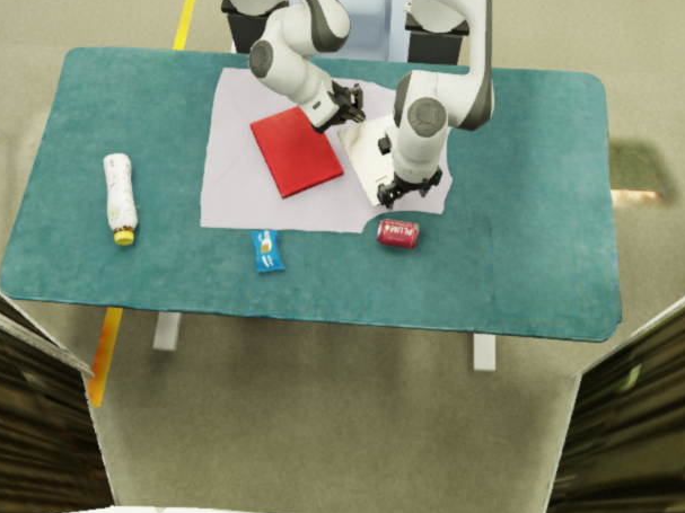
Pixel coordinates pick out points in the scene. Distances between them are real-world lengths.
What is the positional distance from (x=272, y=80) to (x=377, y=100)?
44.8 centimetres

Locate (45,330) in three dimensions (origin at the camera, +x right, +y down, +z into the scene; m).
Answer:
(-0.953, 0.239, 2.107)

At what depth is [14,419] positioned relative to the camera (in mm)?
1469

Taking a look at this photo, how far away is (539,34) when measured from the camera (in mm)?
2607

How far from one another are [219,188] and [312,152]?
0.240m

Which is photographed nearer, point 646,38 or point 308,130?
point 308,130

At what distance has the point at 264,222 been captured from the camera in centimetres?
154.7

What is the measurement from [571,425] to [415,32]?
47.35 inches

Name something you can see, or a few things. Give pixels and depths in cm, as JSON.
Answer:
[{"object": "red flat box", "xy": [290, 133], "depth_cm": 161.9}, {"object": "red drink can", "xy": [392, 228], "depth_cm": 147.1}, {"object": "blue snack packet", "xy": [262, 246], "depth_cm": 149.1}, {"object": "white bottle", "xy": [115, 206], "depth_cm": 150.5}]

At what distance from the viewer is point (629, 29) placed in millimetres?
2604

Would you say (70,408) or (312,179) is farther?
(70,408)

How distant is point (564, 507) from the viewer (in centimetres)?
167.8

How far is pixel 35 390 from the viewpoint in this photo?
1646mm

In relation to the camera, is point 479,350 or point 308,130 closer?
point 308,130

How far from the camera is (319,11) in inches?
48.51

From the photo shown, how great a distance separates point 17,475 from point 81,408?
54.2 centimetres

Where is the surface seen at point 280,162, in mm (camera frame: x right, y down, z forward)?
(-150, -227, 1588)

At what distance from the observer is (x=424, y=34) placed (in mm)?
1749
